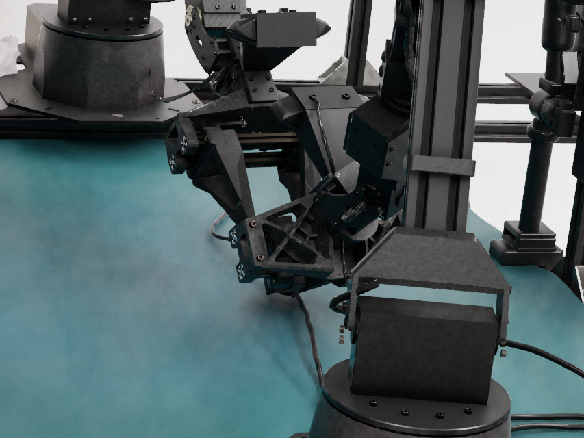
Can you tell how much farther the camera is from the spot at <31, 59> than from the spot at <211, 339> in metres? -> 0.6
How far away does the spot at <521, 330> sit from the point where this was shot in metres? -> 1.9
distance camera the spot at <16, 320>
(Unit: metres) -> 1.8
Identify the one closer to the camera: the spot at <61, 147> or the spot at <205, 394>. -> spot at <205, 394>
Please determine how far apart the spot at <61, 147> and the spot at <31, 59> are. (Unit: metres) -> 0.2
